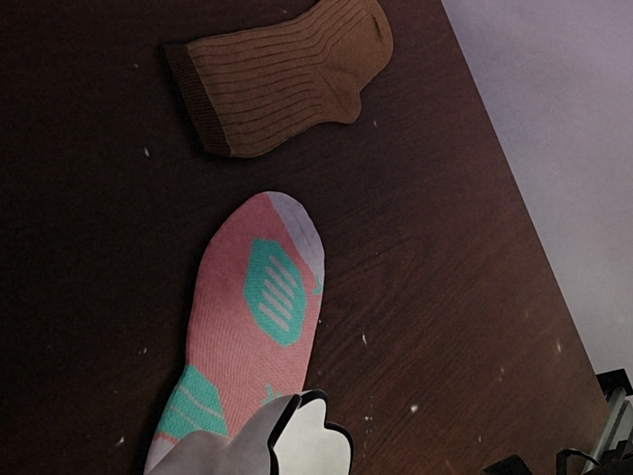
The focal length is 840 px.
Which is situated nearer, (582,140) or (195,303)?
(195,303)

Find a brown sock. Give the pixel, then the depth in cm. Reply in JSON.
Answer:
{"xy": [265, 91], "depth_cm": 57.3}

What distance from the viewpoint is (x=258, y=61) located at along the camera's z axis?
1.887 ft

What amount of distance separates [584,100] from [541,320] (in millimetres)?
254

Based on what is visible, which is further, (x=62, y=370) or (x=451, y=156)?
(x=451, y=156)

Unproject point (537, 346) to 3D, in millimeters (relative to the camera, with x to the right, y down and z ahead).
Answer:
(217, 107, 815)

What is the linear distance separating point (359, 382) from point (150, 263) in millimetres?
183

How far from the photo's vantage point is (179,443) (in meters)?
0.223

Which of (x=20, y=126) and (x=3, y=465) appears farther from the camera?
(x=20, y=126)

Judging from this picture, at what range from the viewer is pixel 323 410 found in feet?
0.823

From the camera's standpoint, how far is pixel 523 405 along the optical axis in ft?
2.464

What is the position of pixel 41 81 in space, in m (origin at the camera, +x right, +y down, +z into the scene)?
(-0.137, -0.078, 0.427)

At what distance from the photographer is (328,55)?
25.87 inches

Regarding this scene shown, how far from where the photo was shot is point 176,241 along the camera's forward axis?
18.39 inches

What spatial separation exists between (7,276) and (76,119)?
0.323ft

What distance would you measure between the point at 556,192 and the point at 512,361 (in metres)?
0.275

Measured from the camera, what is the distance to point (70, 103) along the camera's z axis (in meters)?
0.437

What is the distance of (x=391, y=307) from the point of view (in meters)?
0.623
